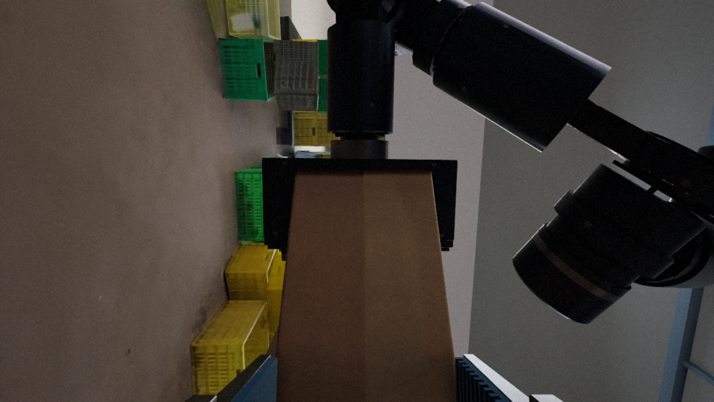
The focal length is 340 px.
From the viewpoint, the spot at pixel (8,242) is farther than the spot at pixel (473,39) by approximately 504 mm.
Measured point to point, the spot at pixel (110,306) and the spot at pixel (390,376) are 1262 mm apart.
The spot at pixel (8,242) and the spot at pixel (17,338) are 223 mm apart.
